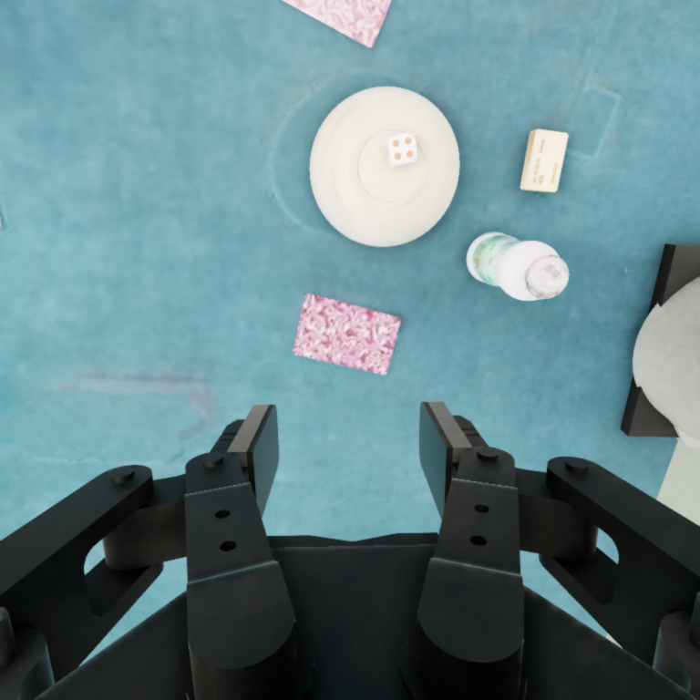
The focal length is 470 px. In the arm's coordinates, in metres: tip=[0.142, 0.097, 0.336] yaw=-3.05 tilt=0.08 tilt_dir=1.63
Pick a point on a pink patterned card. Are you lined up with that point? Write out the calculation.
Pink patterned card: pixel (338, 320)
Going straight down, the gripper lands at: (345, 285)
Offset right in the picture ≈ -0.007 m
Offset up in the picture ≈ -0.030 m
Picture right, in the arm's axes = (cos(yaw), sin(yaw)) = (cos(-3.05), sin(-3.05)) = (-0.996, -0.091)
Picture up, in the arm's axes = (-sin(yaw), cos(yaw)) = (0.091, -0.996)
Move = offset right * picture right + offset up * picture up = -0.007 * (-0.996, -0.091) + (-0.030) * (0.091, -0.996) = (0.004, 0.031) m
Target = tip + move = (0.142, 0.097) + (0.004, 0.031) = (0.146, 0.128) m
Distance to move = sqrt(0.004^2 + 0.031^2) = 0.031 m
Lined up (within 0.02 m)? 0.031 >= 0.02, so no
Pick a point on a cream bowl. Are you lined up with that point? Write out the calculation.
Cream bowl: pixel (368, 213)
Going straight down, the gripper lands at: (345, 285)
Offset right in the picture ≈ 0.018 m
Offset up in the picture ≈ 0.061 m
Picture right, in the arm's axes = (cos(yaw), sin(yaw)) = (cos(-3.05), sin(-3.05)) = (-0.996, -0.091)
Picture up, in the arm's axes = (-sin(yaw), cos(yaw)) = (0.091, -0.996)
Move = offset right * picture right + offset up * picture up = 0.018 * (-0.996, -0.091) + 0.061 * (0.091, -0.996) = (-0.012, -0.062) m
Target = tip + move = (0.142, 0.097) + (-0.012, -0.062) = (0.130, 0.035) m
Distance to move = sqrt((-0.012)^2 + (-0.062)^2) = 0.063 m
Lined up (within 0.02 m)? 0.063 >= 0.02, so no
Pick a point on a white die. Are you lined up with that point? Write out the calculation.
White die: pixel (398, 151)
Going straight down, the gripper lands at: (345, 285)
Offset right in the picture ≈ 0.035 m
Offset up in the picture ≈ 0.098 m
Picture right, in the arm's axes = (cos(yaw), sin(yaw)) = (cos(-3.05), sin(-3.05)) = (-0.996, -0.091)
Picture up, in the arm's axes = (-sin(yaw), cos(yaw)) = (0.091, -0.996)
Move = offset right * picture right + offset up * picture up = 0.035 * (-0.996, -0.091) + 0.098 * (0.091, -0.996) = (-0.026, -0.101) m
Target = tip + move = (0.142, 0.097) + (-0.026, -0.101) = (0.116, -0.004) m
Distance to move = sqrt((-0.026)^2 + (-0.101)^2) = 0.104 m
Lined up (within 0.02 m)? 0.104 >= 0.02, so no
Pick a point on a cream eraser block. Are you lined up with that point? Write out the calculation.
Cream eraser block: pixel (541, 145)
Going straight down, the gripper lands at: (345, 285)
Offset right in the picture ≈ 0.148 m
Offset up in the picture ≈ 0.105 m
Picture right, in the arm's axes = (cos(yaw), sin(yaw)) = (cos(-3.05), sin(-3.05)) = (-0.996, -0.091)
Picture up, in the arm's axes = (-sin(yaw), cos(yaw)) = (0.091, -0.996)
Move = offset right * picture right + offset up * picture up = 0.148 * (-0.996, -0.091) + 0.105 * (0.091, -0.996) = (-0.138, -0.118) m
Target = tip + move = (0.142, 0.097) + (-0.138, -0.118) = (0.004, -0.021) m
Distance to move = sqrt((-0.138)^2 + (-0.118)^2) = 0.182 m
Lined up (within 0.02 m)? 0.182 >= 0.02, so no
